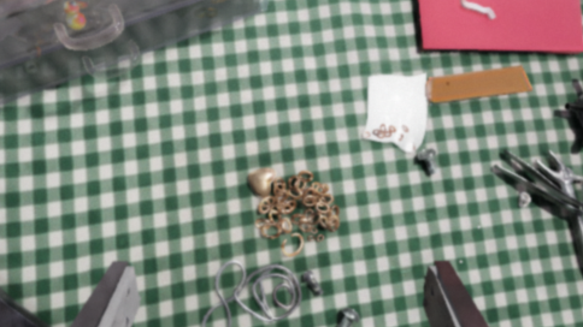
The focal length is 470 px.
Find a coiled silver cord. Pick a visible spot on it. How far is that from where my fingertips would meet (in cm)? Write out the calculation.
Where the fingertips would meet: at (281, 284), depth ~ 13.9 cm
Coiled silver cord: at (252, 274), depth ~ 27.2 cm
Forward = object depth - fingertip depth = 27.2 - 13.9 = 13.3 cm
Right of the fingertips ~ -1.9 cm
Down from the fingertips ~ 3.6 cm
Distance = sqrt(forward**2 + right**2 + down**2) = sqrt(13.3**2 + (-1.9)**2 + 3.6**2) = 13.9 cm
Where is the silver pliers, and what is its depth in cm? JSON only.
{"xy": [566, 177], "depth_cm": 30.8}
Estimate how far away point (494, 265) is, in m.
0.297
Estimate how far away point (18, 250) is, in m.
0.260
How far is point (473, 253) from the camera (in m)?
0.296
